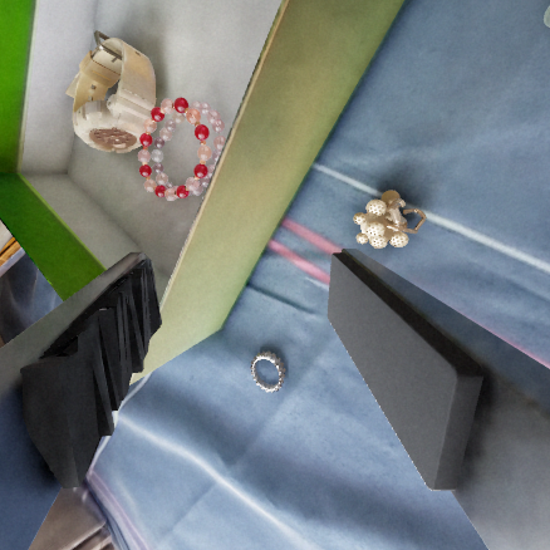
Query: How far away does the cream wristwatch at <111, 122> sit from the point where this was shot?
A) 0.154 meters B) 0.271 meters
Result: A)
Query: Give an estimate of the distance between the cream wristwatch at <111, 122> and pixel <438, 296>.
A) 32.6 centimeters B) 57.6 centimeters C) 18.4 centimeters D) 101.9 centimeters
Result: C)
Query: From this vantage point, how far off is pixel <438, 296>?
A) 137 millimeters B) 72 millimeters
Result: A)
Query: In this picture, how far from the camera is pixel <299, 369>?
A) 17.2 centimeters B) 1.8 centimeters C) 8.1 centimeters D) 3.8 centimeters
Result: A)
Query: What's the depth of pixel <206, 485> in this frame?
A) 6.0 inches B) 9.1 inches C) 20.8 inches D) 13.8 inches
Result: B)
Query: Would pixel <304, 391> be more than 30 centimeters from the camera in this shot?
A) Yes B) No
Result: B)
